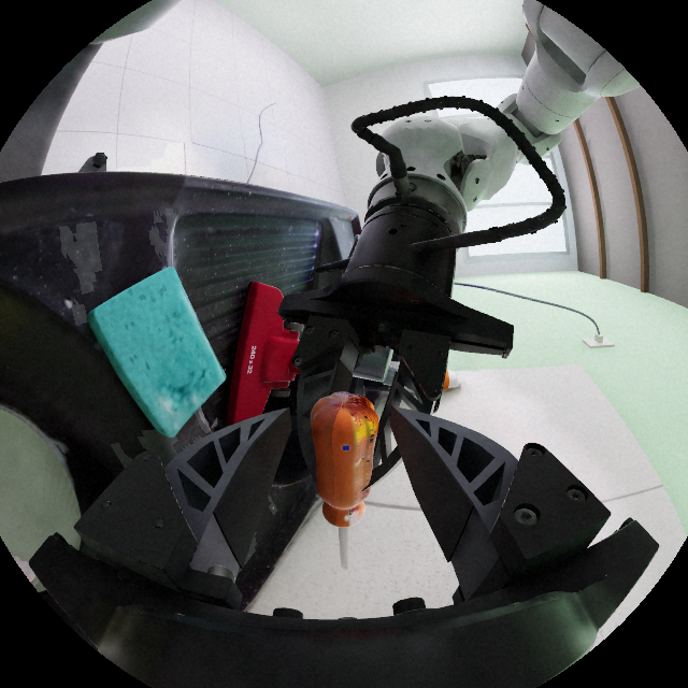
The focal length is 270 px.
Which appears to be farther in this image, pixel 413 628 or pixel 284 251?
pixel 284 251

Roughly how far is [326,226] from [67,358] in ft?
1.766

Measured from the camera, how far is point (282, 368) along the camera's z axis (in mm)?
464

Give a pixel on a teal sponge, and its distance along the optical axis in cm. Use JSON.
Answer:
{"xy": [166, 342], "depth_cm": 19.9}

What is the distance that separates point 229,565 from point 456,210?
21.8 centimetres

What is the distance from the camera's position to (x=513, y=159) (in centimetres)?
21.6

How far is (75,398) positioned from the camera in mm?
177

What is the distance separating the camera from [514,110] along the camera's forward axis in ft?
0.818

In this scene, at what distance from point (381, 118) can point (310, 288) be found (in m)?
0.500

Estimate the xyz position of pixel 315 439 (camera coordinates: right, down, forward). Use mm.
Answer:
(-12, 38, 105)

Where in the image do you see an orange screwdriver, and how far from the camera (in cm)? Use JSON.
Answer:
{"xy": [341, 476], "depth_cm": 10.8}

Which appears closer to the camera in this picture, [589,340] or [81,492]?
[81,492]

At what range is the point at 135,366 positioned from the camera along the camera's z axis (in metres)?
0.171

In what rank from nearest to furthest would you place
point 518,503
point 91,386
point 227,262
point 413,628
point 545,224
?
point 413,628 < point 518,503 < point 545,224 < point 91,386 < point 227,262

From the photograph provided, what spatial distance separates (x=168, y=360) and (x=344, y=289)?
16.7 cm

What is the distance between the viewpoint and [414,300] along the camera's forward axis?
0.440 feet

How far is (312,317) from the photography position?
0.512 ft

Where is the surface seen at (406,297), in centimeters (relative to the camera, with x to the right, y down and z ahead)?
(3.2, -2.4, 13.5)

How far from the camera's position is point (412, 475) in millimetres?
88
